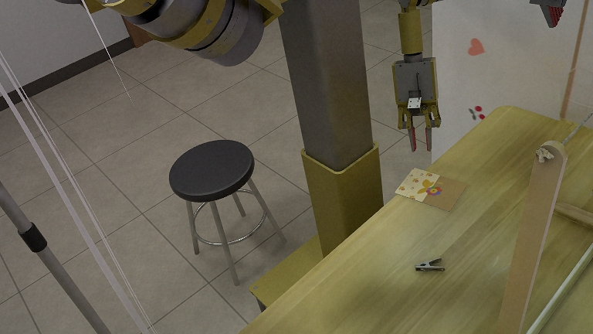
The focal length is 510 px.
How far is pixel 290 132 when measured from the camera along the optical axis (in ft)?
8.89

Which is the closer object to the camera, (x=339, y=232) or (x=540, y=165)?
(x=540, y=165)

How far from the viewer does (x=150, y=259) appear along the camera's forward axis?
2.18m

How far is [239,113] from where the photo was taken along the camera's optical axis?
2.95 meters

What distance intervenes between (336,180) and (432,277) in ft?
1.02

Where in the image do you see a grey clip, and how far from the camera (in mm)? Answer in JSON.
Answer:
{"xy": [419, 267], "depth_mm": 988}

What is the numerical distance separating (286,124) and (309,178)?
1541mm

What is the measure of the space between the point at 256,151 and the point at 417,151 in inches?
31.91

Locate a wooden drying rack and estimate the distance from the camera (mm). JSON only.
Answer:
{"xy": [536, 203], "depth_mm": 567}

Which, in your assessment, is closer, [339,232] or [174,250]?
[339,232]

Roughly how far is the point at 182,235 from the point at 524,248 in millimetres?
1835

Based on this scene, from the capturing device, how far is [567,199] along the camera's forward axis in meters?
1.07

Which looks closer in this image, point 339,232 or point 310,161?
point 310,161

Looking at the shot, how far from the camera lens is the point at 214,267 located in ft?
6.83

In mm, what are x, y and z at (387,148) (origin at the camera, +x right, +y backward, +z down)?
(445, -2470, -92)

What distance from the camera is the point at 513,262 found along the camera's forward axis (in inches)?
24.84

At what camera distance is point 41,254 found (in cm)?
89.9

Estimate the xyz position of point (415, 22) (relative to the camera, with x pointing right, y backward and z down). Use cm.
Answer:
(25.3, -108.3, -30.9)

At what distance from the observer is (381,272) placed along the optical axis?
1009mm
